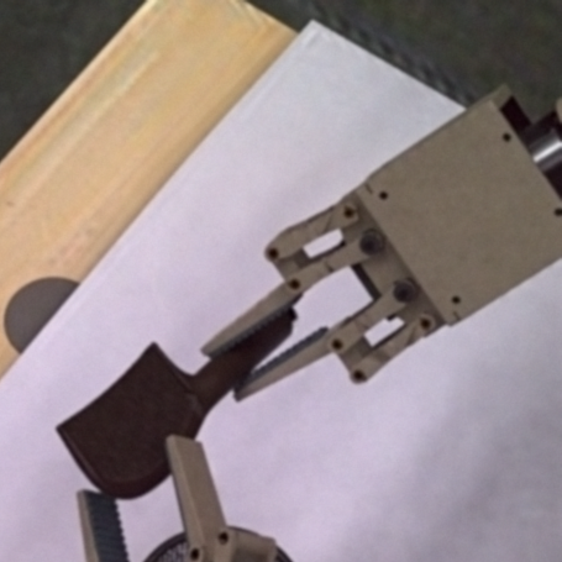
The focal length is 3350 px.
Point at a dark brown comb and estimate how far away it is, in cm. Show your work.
Pixel: (124, 413)
Endpoints: (148, 345), (208, 414)
Apparent size = sqrt((208 - 148)^2 + (414 - 345)^2) = 91 px
Real size: about 4.4 cm
Depth = focal length * real size / apparent size = 3350 * 4.4 / 91 = 162.0 cm
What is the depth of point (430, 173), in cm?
159.1
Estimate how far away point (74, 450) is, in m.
1.54
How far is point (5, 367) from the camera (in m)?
1.91
